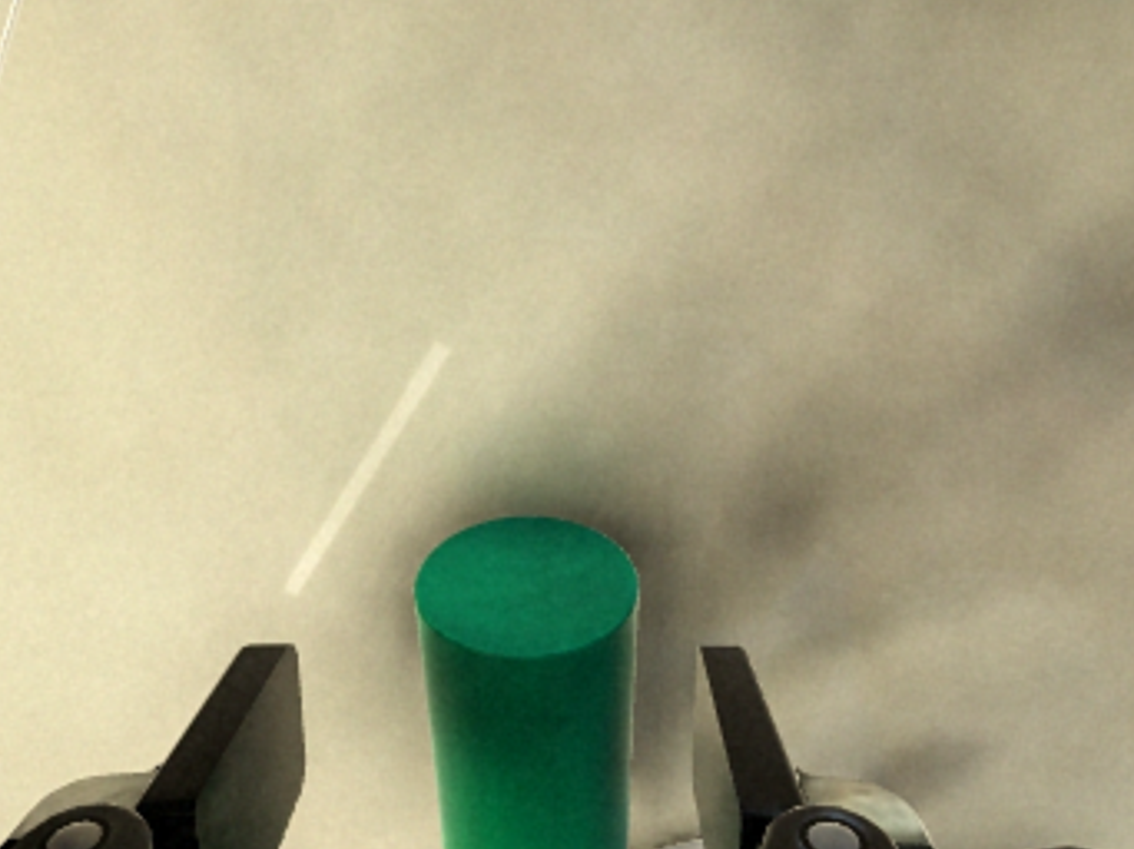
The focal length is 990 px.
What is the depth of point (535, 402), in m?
0.137
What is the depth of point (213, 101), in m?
0.116
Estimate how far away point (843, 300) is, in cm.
12.8
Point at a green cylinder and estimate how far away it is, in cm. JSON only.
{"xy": [528, 830], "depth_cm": 13.8}
